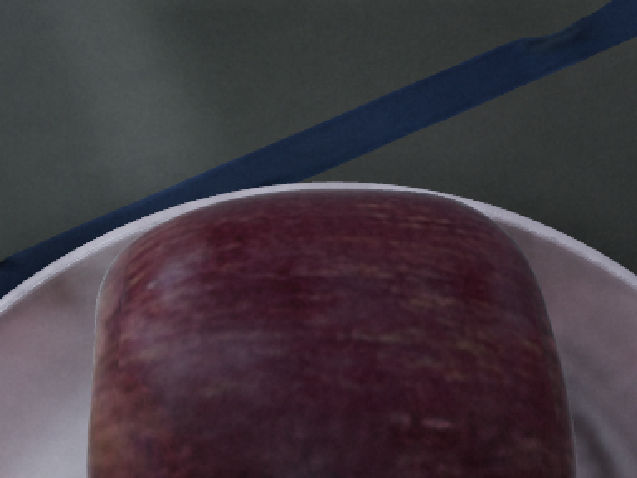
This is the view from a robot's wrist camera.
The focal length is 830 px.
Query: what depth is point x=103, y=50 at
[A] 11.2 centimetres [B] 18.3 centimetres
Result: [B] 18.3 centimetres
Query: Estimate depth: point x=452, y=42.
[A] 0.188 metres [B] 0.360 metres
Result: [A] 0.188 metres
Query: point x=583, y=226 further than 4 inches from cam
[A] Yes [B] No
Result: [A] Yes
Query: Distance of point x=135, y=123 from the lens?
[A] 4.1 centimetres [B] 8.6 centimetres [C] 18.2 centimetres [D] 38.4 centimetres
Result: [C] 18.2 centimetres
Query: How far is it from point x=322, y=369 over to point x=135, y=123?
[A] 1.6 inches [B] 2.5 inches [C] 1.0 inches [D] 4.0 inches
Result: [D] 4.0 inches
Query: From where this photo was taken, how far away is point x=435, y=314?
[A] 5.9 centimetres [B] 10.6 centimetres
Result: [B] 10.6 centimetres
